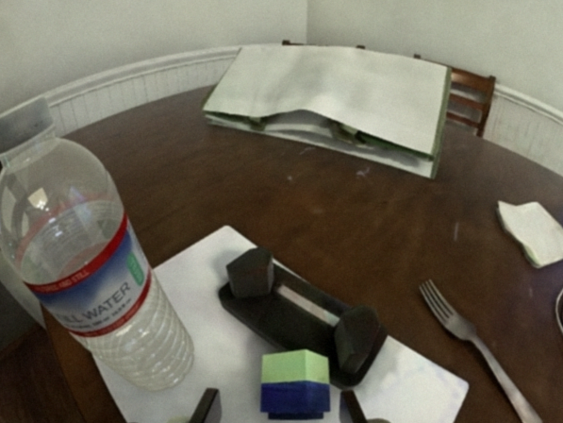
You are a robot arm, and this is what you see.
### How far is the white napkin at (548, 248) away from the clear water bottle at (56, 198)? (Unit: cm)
51.4 centimeters or so.

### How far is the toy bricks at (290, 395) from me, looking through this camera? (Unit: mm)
Roughly 126 millimeters from the viewpoint.

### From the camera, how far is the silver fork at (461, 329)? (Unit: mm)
Depth: 185 millimeters.

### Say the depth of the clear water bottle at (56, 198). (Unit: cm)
I'd estimate 6.7 centimeters.

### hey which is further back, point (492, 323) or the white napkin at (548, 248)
It would be the white napkin at (548, 248).

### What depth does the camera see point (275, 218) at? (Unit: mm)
Maybe 329 millimeters.

